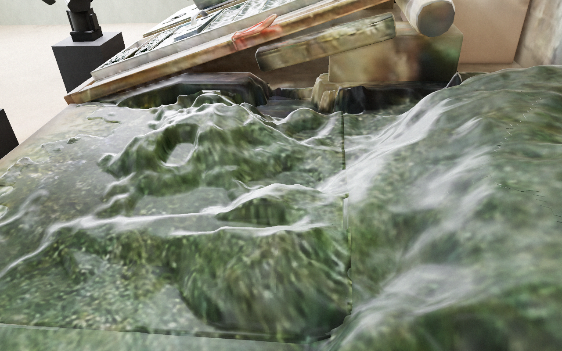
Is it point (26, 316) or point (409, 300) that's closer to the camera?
point (409, 300)
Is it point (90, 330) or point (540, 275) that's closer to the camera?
point (540, 275)
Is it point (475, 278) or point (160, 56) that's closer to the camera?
point (475, 278)
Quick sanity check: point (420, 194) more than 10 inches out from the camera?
yes
